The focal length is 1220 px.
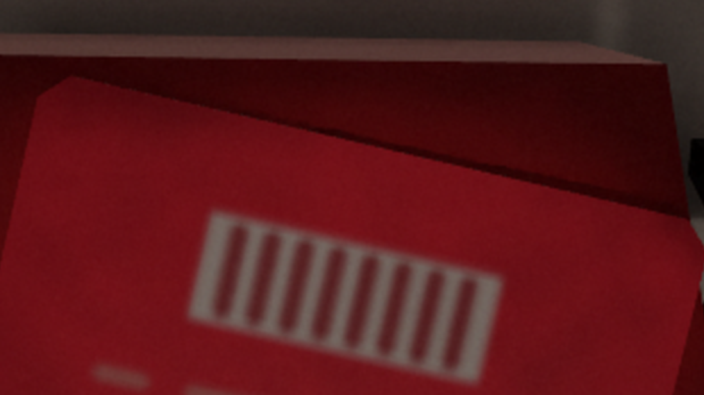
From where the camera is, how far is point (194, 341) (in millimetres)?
89

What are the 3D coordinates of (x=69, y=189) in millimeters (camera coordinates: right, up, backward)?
(-20, 1, -87)

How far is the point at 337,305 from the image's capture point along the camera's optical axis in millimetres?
89

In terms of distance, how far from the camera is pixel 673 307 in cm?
9.0

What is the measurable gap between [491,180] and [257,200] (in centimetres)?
1.7

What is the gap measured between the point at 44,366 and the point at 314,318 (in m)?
0.02

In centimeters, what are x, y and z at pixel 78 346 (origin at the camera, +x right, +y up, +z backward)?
(-2.0, -1.1, -8.8)

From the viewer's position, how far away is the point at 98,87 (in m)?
0.09

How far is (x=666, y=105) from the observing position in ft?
0.30

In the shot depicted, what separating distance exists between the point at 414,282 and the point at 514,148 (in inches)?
0.49

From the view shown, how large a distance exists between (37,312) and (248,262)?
0.02 m

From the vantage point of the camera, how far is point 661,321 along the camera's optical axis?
0.296 feet

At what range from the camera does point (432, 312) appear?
8.9cm

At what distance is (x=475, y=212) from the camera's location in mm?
89

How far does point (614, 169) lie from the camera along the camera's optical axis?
0.09 m

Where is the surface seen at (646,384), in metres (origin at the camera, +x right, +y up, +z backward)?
(0.022, -0.014, -0.091)
